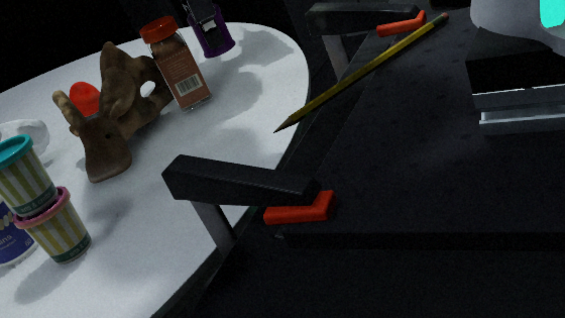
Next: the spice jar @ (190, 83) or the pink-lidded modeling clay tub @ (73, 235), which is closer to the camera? The pink-lidded modeling clay tub is closer to the camera.
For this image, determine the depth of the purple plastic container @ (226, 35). Estimated at 77.1 cm.
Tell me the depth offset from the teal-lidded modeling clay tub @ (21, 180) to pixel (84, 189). Around 16.8 cm, I think.
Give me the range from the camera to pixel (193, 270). Roughly 43.8 cm.
